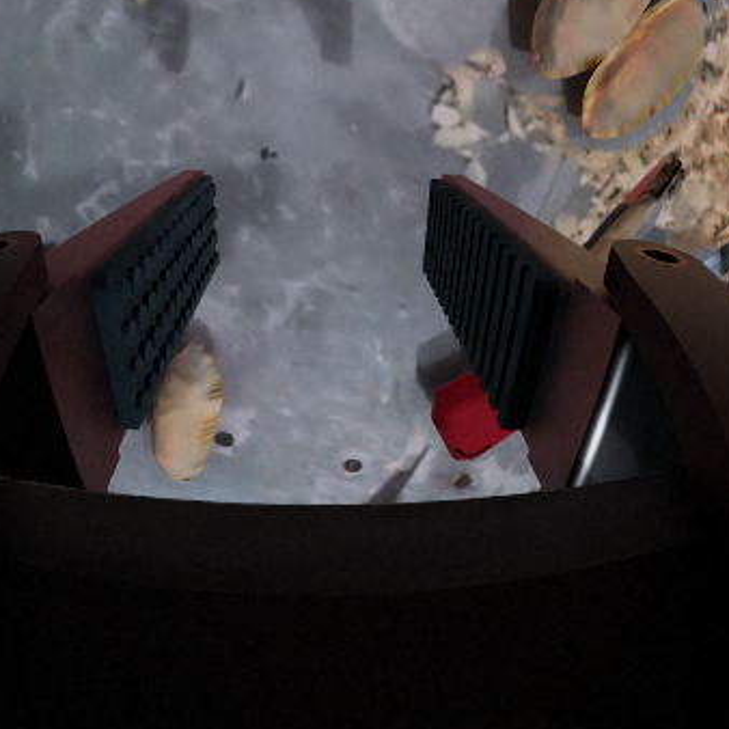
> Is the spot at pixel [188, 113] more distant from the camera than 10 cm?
yep
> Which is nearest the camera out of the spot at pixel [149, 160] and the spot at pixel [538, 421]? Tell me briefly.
The spot at pixel [538, 421] is nearer.
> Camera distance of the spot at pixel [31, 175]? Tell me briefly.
Roughly 16 cm from the viewpoint.
